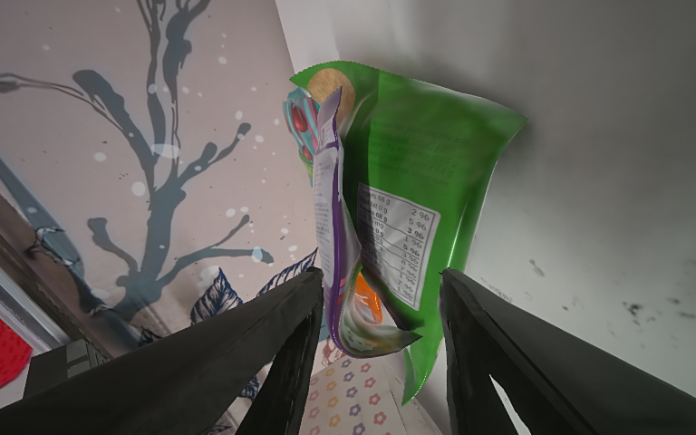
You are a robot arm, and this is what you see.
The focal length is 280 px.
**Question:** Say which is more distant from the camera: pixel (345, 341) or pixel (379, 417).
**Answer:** Of the pair pixel (345, 341) and pixel (379, 417), the one farther out is pixel (379, 417).

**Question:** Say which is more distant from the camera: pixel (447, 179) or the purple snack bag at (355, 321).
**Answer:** Of the pair pixel (447, 179) and the purple snack bag at (355, 321), the one farther out is the purple snack bag at (355, 321).

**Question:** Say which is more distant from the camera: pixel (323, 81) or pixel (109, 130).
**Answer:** Of the pair pixel (323, 81) and pixel (109, 130), the one farther out is pixel (109, 130).

